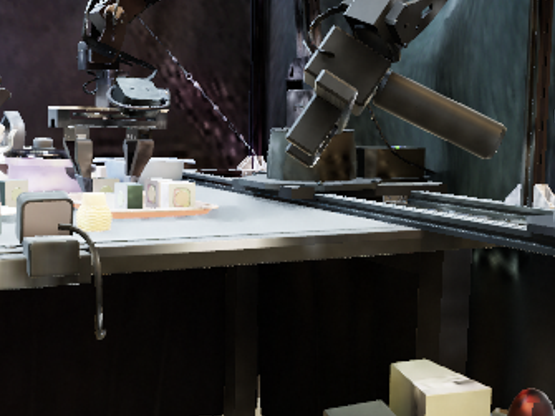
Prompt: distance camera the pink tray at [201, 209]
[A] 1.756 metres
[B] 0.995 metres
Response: [B] 0.995 metres

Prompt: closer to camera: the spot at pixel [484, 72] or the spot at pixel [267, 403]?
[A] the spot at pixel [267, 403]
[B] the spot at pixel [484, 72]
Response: [B] the spot at pixel [484, 72]

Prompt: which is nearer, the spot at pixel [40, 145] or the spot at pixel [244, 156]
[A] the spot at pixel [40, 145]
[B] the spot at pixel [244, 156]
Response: [A] the spot at pixel [40, 145]

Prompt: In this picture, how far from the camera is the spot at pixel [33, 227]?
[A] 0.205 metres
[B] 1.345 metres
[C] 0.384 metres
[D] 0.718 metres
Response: [D] 0.718 metres

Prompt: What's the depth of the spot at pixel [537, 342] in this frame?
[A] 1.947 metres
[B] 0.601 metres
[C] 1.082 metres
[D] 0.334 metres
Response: [C] 1.082 metres

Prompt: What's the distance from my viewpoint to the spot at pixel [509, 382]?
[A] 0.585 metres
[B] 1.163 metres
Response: [B] 1.163 metres

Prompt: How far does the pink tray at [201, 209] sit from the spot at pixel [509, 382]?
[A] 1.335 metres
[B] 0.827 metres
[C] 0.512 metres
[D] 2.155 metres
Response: [C] 0.512 metres

